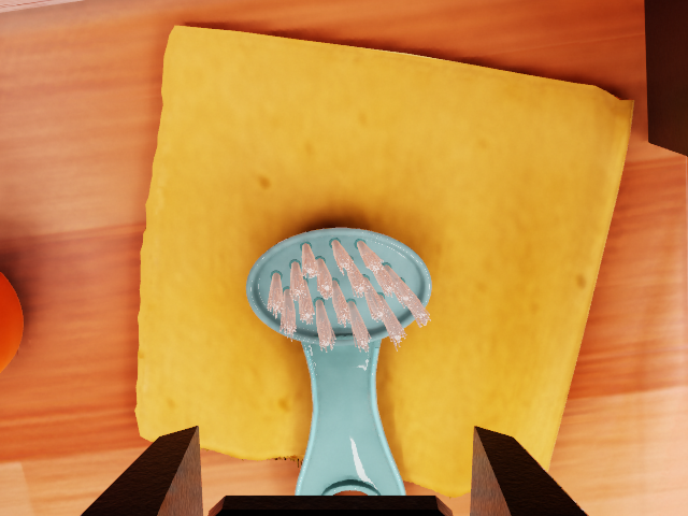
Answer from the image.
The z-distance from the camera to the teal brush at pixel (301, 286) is 158 mm.
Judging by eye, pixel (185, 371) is 202 mm from the camera.
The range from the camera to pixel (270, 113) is 183 mm.
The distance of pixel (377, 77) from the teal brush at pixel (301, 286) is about 55 mm.
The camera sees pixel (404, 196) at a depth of 188 mm.
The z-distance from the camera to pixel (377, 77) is 181 mm.
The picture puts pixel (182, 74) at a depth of 181 mm.
